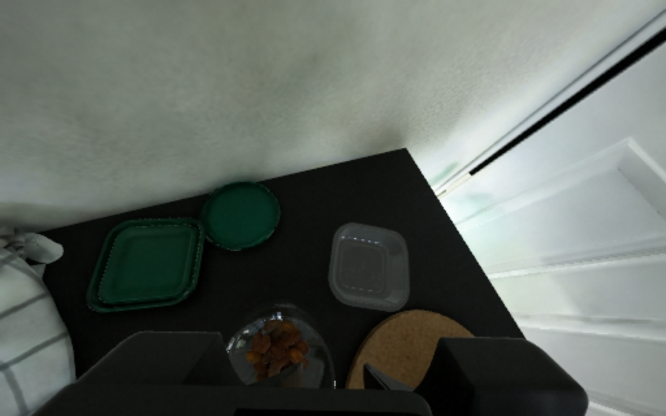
the green round plastic lid located at (258, 209) depth ... 27 cm
measured depth of the green square tub lid located at (165, 278) ... 22 cm
depth diff the spot at (315, 259) - the spot at (514, 411) ... 22 cm
estimated depth of the clear plastic container located at (363, 258) ... 27 cm
the spot at (459, 367) camera distance ... 4 cm
the spot at (11, 273) z distance from camera ... 17 cm
camera range to the spot at (444, 321) ... 25 cm
the green round plastic lid located at (258, 209)–the clear plastic container located at (363, 258) distance ... 15 cm
